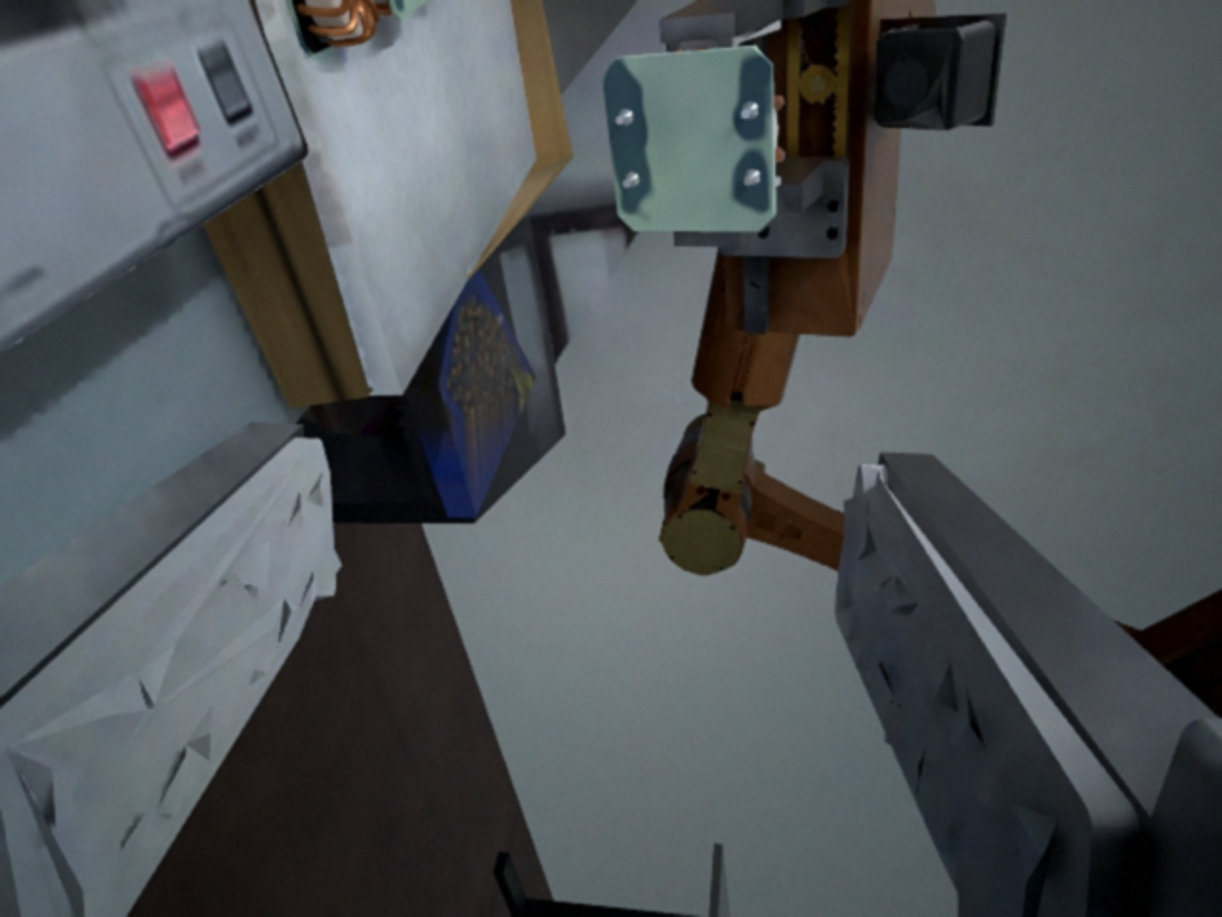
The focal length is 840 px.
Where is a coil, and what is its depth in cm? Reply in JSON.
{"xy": [707, 121], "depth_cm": 17.1}
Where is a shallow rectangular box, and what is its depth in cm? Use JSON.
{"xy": [298, 329], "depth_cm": 32.1}
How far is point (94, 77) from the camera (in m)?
0.18
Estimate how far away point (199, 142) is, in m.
0.21
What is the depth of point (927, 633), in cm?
5.1
